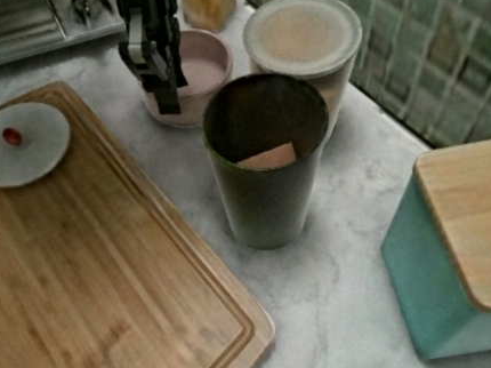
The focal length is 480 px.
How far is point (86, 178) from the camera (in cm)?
50.7
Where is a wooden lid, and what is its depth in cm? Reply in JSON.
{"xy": [489, 223], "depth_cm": 31.3}
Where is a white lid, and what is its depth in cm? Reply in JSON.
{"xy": [43, 142], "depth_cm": 52.4}
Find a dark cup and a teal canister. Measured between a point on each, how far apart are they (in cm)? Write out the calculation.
Dark cup: pixel (271, 199), depth ≈ 36.7 cm
Teal canister: pixel (453, 330), depth ≈ 33.8 cm
Difference across the image ≈ 15.5 cm
Depth difference = 36.7 - 33.8 = 2.9 cm
Straight-line distance = sqrt(difference across the image^2 + depth difference^2) = sqrt(15.5^2 + 2.9^2) = 15.8 cm
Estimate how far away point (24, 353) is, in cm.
41.8
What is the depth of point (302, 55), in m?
0.413
